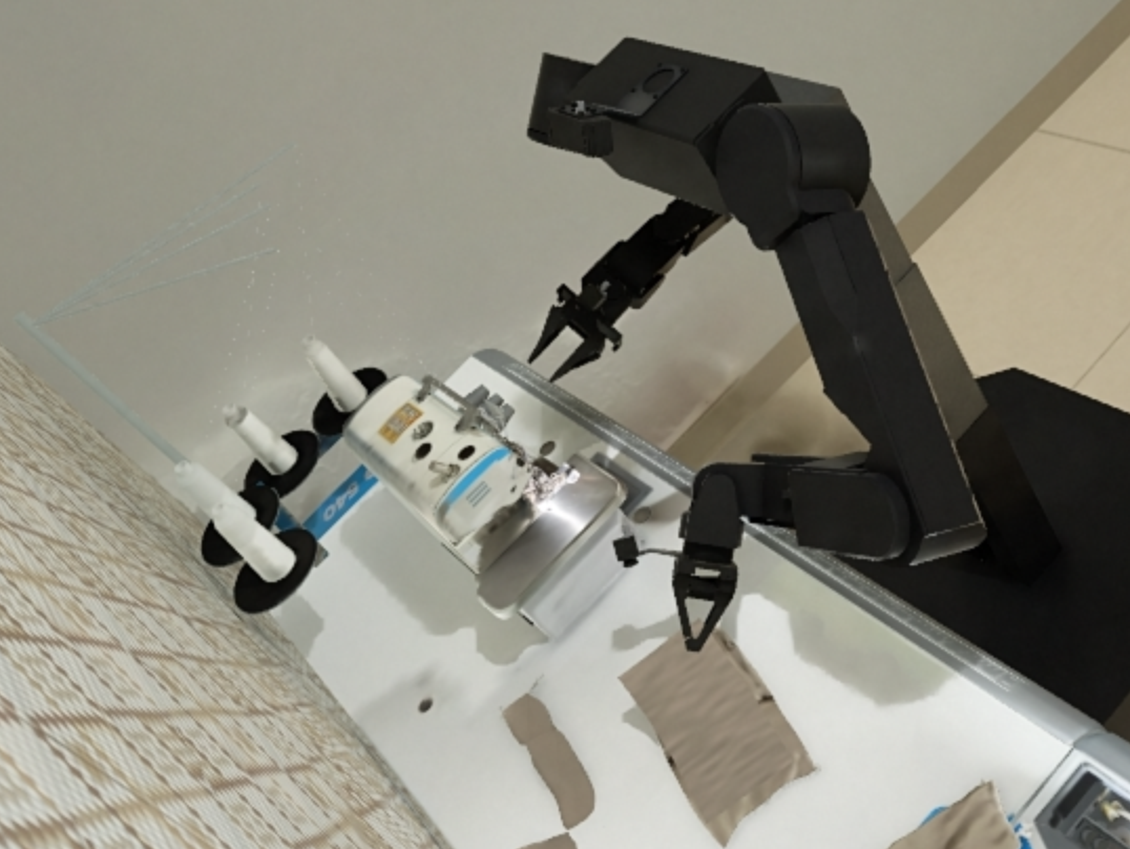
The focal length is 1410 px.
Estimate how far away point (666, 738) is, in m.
1.546
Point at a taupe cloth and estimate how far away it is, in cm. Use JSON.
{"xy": [973, 841], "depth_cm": 130.7}
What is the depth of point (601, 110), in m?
1.469
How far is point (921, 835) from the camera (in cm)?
133.9
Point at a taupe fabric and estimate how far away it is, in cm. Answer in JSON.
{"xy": [526, 732], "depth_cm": 166.4}
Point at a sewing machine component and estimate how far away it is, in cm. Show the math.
Location: (584, 515)
Opposite edges: (520, 609), (617, 479)
Apparent size = √((617 - 520)² + (609 - 479)²) = 162 px
Real size ≈ 19.7 cm
Distance from the camera = focal length · real size / apparent size = 1410 · 19.7 / 162 = 171.5 cm
